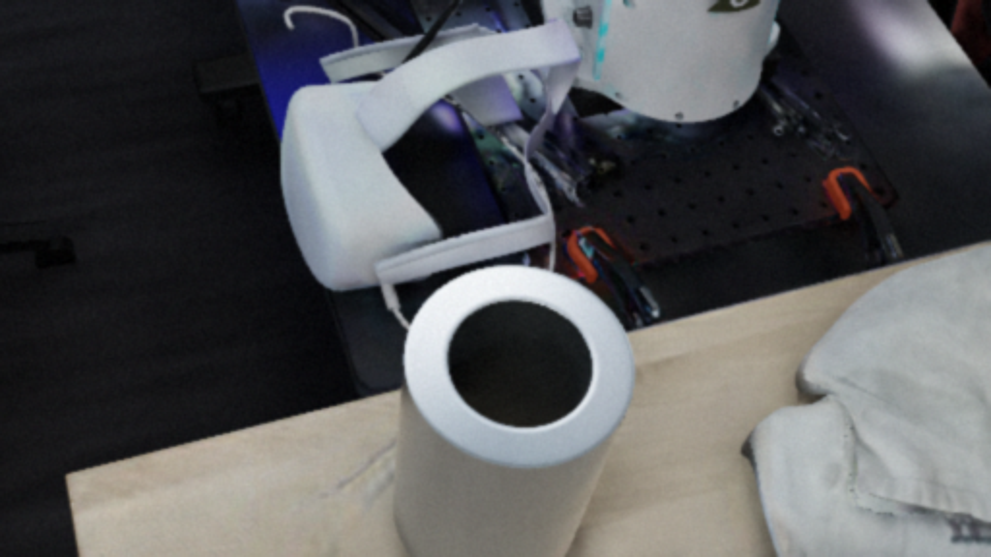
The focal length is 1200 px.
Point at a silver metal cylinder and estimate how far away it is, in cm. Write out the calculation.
Position in the image: (564, 378)
Edge pixels: (401, 405), (620, 423)
Size in the image = √((620 - 401)² + (423 - 405)²) = 220 px
Real size ≈ 9.4 cm
Distance from the camera = focal length × real size / size in the image = 1200 × 9.4 / 220 = 51.3 cm
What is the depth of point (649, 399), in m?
0.69
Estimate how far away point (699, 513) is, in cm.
65.3
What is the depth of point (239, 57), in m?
1.80
